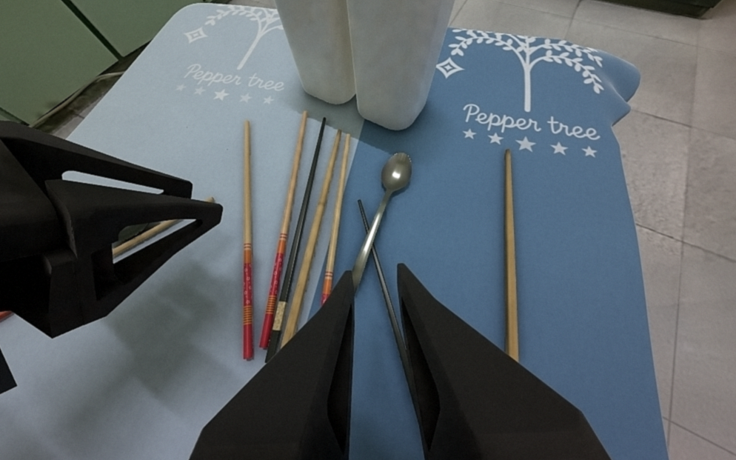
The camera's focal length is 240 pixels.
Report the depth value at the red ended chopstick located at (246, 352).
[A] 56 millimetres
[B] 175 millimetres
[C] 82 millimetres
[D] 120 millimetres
[B] 175 millimetres
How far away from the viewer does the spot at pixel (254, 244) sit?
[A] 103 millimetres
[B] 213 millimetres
[B] 213 millimetres
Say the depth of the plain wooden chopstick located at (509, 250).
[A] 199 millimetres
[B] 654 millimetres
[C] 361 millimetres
[A] 199 millimetres
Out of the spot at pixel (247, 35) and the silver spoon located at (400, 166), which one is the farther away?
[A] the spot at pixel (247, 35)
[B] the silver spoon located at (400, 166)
[A] the spot at pixel (247, 35)
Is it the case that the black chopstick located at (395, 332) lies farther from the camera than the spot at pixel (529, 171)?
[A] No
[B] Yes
[A] No
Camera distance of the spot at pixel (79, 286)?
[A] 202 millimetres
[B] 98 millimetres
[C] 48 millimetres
[B] 98 millimetres
